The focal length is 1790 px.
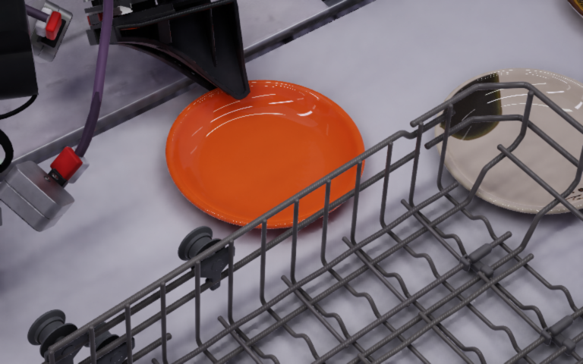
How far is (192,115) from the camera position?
4.564 ft

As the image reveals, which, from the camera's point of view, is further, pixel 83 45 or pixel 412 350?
pixel 83 45

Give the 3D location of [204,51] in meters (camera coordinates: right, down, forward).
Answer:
(-0.067, -0.100, 1.376)

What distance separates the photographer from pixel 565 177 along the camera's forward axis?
138.1 centimetres

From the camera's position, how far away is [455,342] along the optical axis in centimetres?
126.7

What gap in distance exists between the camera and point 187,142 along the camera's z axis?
1380 mm

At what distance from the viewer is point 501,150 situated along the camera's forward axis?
1334 mm

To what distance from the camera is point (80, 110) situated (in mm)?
1411

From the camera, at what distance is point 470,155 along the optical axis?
139.1 centimetres

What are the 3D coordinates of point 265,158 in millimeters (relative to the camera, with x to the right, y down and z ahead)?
(-20, -18, 1380)

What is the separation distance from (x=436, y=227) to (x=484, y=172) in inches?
2.12

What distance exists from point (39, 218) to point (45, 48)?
0.203 meters

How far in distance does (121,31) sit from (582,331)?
0.405 m

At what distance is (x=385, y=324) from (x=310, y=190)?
0.117 m

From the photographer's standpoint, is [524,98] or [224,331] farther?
[524,98]

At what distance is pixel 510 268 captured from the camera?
1.302 m

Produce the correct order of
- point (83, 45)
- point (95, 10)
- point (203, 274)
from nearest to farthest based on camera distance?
1. point (203, 274)
2. point (95, 10)
3. point (83, 45)
